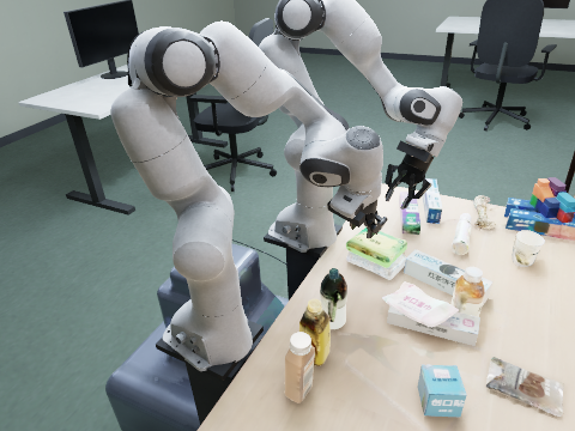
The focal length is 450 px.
Query: How far do you reckon the colourful toy building blocks seen at column 545, row 207 is from the green tissue pack seen at column 385, row 255?
A: 58.2 centimetres B: 132.2 centimetres C: 87.7 centimetres
Result: A
Query: is the green tissue pack seen at column 385, row 255 behind the flat foil packet seen at column 527, row 389 depth-wise
A: Yes B: No
Result: A
Query: Can you measure the flat foil packet seen at column 527, row 389 to the brown bottle seen at column 296, row 387?
A: 48.4 centimetres B: 28.1 centimetres C: 83.5 centimetres
Result: A
Query: Check whether the distance from the camera to the pink white packet seen at column 431, row 309 is below 200 centimetres.
A: Yes B: No
Result: A
Query: How far does the camera sit from the colourful toy building blocks seen at column 545, row 207?
A: 140.9 centimetres B: 202.6 centimetres
Result: A
Query: Check: the spot at column 173, row 364 nearer than 70 centimetres to camera?
A: No B: Yes
Result: A
Query: I want to know how far the spot at column 533, row 310 is from the pink white packet seen at column 431, row 309.
A: 29.7 centimetres B: 87.1 centimetres C: 50.9 centimetres
Result: A
Query: What is the direct line distance between the spot at column 173, row 364 and the spot at column 427, row 186?
A: 45.2 centimetres B: 98.7 centimetres
Result: B
